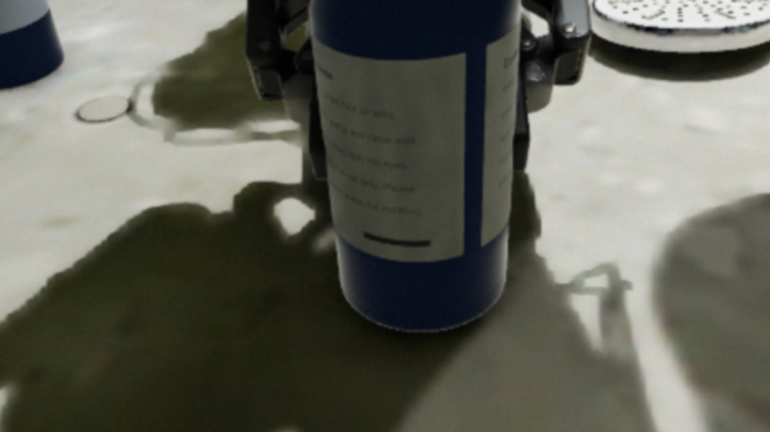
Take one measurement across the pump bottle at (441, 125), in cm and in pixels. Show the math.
Actual size: about 6.8 cm
Edges: (322, 125), (514, 125)
Apparent size = 514 - 322 = 192 px
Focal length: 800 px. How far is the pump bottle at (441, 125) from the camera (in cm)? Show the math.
Depth = focal length * actual size / apparent size = 800 * 6.8 / 192 = 28.3 cm
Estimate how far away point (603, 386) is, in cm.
29.5
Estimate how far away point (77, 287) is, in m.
0.368
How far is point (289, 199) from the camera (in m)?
0.409
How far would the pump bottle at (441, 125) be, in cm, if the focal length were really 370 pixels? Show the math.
Depth = focal length * actual size / apparent size = 370 * 6.8 / 192 = 13.1 cm
